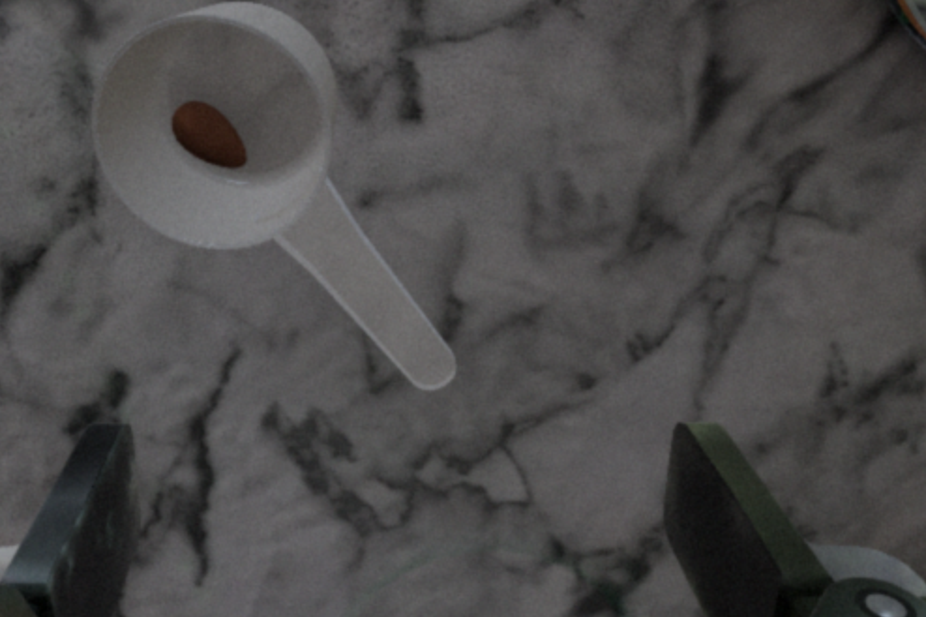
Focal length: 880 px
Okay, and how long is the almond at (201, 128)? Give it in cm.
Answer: Maybe 2.0 cm.
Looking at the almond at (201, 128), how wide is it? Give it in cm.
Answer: It's about 1.2 cm across.
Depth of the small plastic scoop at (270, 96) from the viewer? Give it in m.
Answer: It's roughly 0.216 m from the lens.
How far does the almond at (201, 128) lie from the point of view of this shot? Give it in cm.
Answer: I'd say 21.0 cm.
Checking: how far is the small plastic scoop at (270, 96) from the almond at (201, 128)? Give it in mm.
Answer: I get 19 mm.
